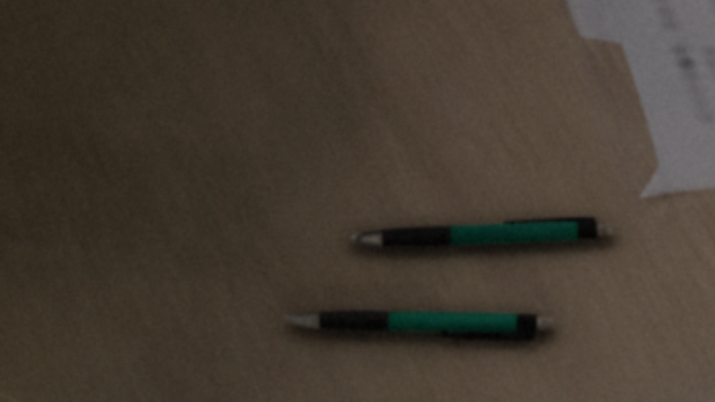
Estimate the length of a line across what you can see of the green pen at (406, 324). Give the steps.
Physical size ~ 14.5 cm
Opposite edges: (287, 322), (553, 327)
Size in pixels = sqrt((553 - 287)**2 + (327 - 322)**2) = 266 px
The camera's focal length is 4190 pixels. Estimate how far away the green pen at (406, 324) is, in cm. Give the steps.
Depth = focal length * physical size / size in pixels = 4190 * 14.5 / 266 = 228.4 cm
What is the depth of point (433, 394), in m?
2.24
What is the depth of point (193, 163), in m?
2.36
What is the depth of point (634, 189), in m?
2.33
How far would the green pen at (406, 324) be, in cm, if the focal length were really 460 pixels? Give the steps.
Depth = focal length * physical size / size in pixels = 460 * 14.5 / 266 = 25.1 cm
